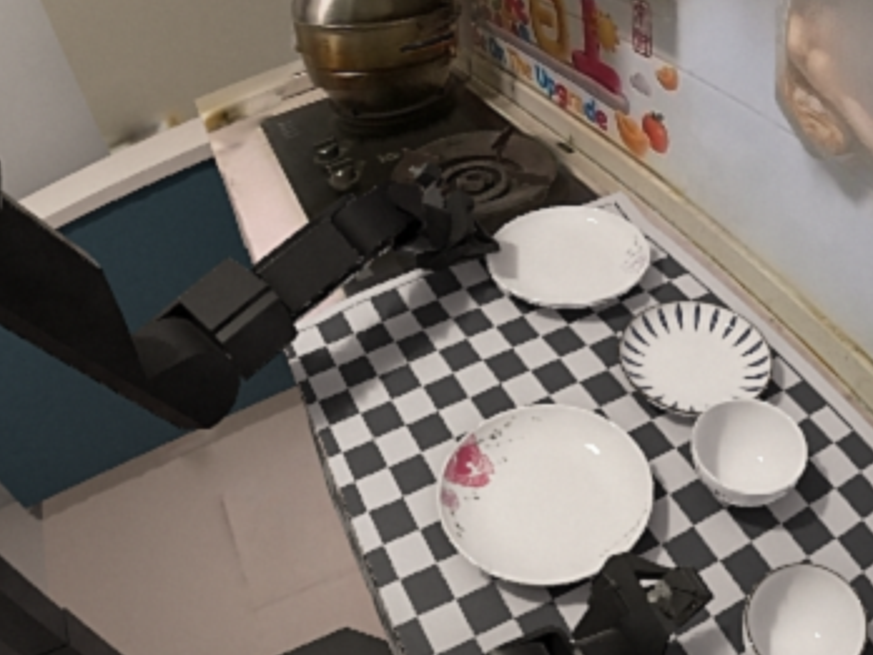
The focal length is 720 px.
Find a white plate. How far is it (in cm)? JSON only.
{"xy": [570, 239], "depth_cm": 95.3}
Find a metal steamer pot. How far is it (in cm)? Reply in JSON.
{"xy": [359, 38], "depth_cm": 111.5}
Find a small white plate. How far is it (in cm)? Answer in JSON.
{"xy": [693, 345], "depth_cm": 78.9}
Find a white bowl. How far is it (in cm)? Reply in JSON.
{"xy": [736, 432], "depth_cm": 68.1}
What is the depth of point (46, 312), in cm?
56.3
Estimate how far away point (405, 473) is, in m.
0.766
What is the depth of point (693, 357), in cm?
77.7
